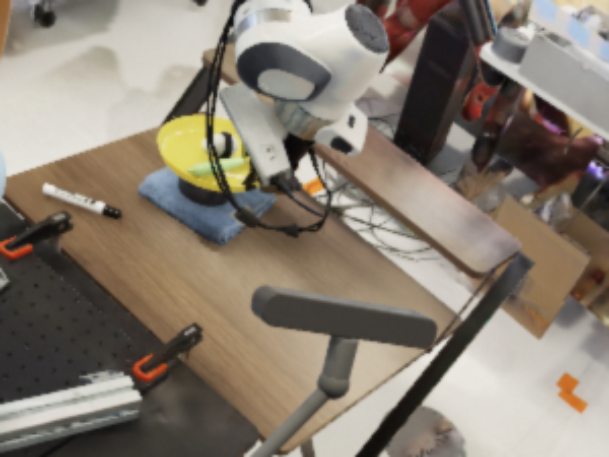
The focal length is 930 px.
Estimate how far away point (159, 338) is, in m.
1.307
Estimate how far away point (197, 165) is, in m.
1.375
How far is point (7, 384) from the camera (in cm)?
112.4
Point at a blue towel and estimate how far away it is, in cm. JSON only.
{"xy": [155, 189], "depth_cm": 147.8}
